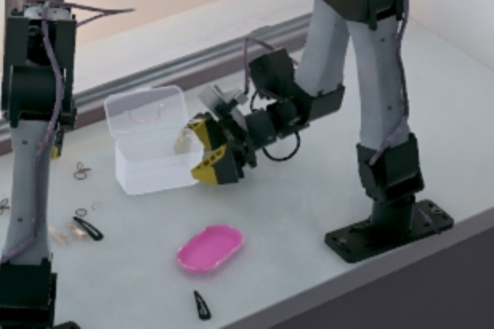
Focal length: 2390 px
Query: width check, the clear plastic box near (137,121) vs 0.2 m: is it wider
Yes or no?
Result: No.
